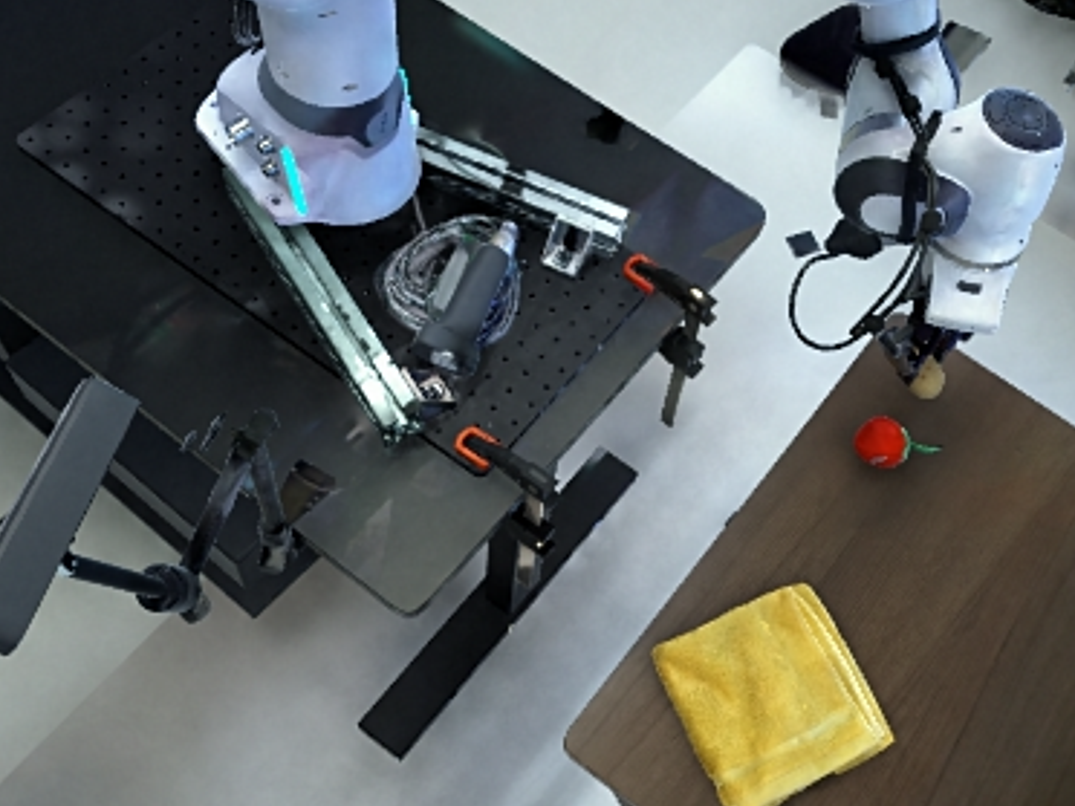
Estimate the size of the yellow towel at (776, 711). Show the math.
Real span ≈ 17.0 cm
Opposite edges: (725, 612), (814, 782)
Span in the image = √((814 - 725)² + (782 - 612)²) = 192 px
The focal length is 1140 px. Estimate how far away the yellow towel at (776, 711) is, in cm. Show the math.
Depth = focal length · real span / span in the image = 1140 · 17.0 / 192 = 100.9 cm
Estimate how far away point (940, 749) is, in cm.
106.5
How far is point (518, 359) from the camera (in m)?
1.106
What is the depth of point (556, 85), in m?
1.290
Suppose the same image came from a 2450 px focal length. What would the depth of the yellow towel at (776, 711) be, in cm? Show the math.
Depth = focal length · real span / span in the image = 2450 · 17.0 / 192 = 216.9 cm
